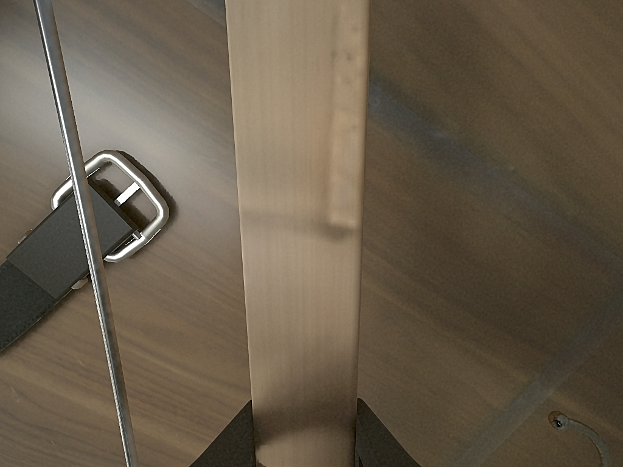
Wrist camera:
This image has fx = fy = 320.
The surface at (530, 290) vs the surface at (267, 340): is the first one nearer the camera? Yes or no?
No.

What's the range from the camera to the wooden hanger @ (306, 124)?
6.5 cm.

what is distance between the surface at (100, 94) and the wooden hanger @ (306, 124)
15.2 cm.

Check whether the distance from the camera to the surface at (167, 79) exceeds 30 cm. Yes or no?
No.

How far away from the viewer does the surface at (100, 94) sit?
16.2 cm.

